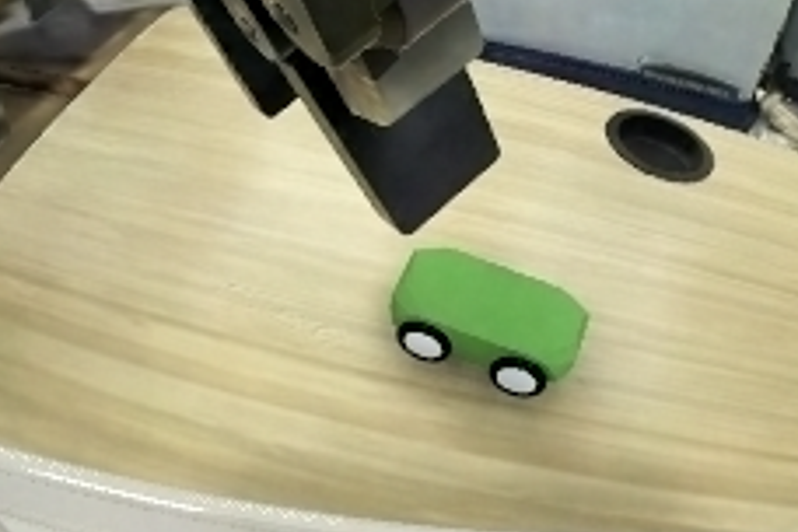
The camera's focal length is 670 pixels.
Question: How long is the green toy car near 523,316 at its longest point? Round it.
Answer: roughly 0.10 m

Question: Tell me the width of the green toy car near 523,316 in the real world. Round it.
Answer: roughly 0.06 m

